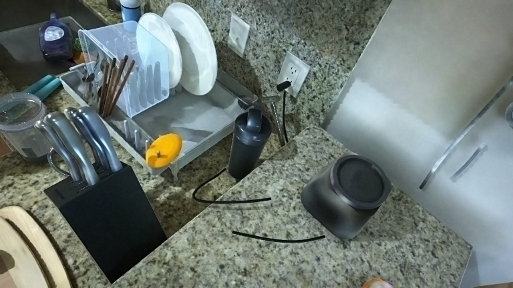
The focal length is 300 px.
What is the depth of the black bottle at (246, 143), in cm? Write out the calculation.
True size ≈ 7.8 cm
Endpoints: (232, 139), (263, 149)
Size in the image = √((263 - 232)² + (149 - 139)²) = 33 px
Depth = focal length × true size / size in the image = 300 × 7.8 / 33 = 70.9 cm
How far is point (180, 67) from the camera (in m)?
0.835
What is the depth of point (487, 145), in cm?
60.0
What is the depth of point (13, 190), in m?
0.683
